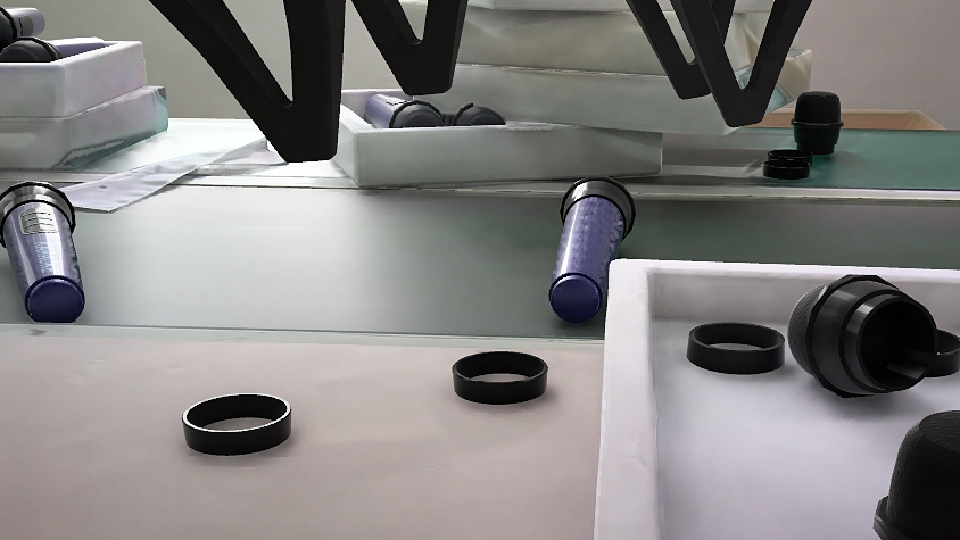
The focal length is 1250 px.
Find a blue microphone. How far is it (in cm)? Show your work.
Pixel: (27, 208)
Edge pixels: (9, 256), (74, 248)
Span in pixels = √((74 − 9)² + (256 − 248)²) = 65 px
Physical span ≈ 3.8 cm
Distance = focal length × physical span / span in pixels = 1250 × 3.8 / 65 = 73.1 cm
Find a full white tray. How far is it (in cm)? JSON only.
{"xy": [90, 72], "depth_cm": 115.3}
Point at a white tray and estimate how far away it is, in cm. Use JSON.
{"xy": [35, 139], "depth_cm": 109.9}
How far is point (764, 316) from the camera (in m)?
0.604
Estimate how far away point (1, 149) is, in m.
1.101
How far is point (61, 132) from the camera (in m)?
1.098
